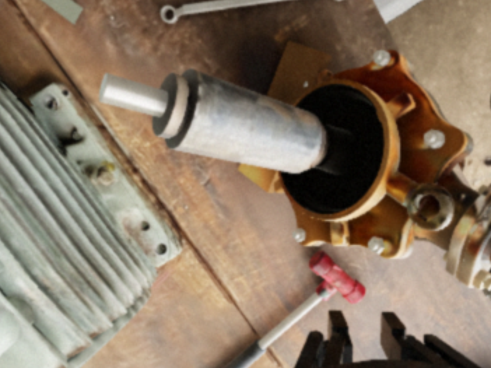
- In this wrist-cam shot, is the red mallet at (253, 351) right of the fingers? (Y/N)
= N
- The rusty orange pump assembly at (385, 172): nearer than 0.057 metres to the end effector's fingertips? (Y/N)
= N
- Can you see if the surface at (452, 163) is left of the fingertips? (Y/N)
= N
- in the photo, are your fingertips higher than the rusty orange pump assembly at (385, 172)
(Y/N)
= N
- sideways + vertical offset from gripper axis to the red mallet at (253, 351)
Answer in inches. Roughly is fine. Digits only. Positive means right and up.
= -4, -7
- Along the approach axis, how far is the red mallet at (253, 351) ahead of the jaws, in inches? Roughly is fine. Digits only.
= 12
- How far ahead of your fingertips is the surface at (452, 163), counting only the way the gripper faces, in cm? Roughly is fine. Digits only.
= 7
